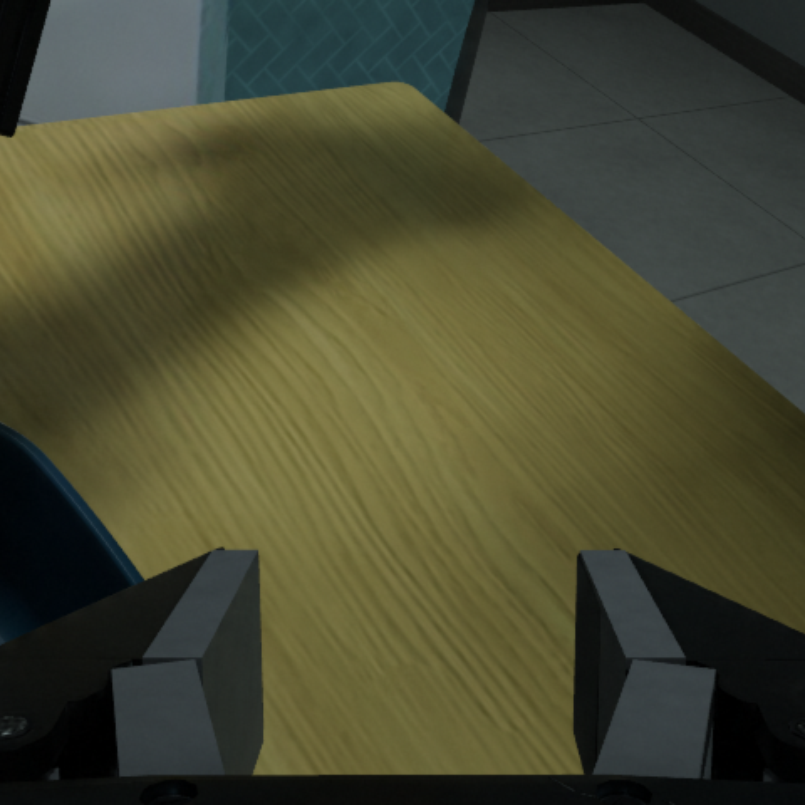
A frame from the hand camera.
Is the point at 108,317 sitting left or right of the fingertips? Tell me briefly. For the point at 108,317, it's left.
Is the point at 353,664 sitting left or right of the fingertips? Tell me briefly. For the point at 353,664, it's left.
What's the distance from my viewpoint to the point at 353,664, in inches? Tell me briefly. Around 15.1 inches.
Along the tool's pointing axis, how far past the tip is the point at 108,317, in inches? Tell me briefly. 13.9 inches from the fingertips.
